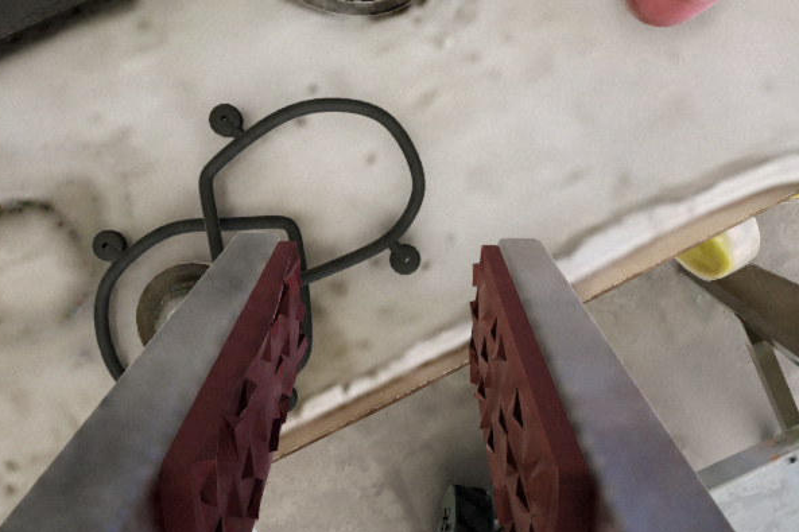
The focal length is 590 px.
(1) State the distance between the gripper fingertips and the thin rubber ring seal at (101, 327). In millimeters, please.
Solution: around 64 mm
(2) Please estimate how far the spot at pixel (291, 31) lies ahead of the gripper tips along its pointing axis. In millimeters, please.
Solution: around 50 mm
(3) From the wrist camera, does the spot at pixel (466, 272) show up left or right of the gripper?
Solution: right
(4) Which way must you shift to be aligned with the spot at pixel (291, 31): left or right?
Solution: left
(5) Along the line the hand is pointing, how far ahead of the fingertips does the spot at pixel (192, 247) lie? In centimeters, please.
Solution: around 3.6 cm
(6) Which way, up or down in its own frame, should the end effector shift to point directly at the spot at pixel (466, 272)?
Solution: down
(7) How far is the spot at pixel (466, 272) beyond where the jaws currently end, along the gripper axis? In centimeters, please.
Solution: around 3.7 cm
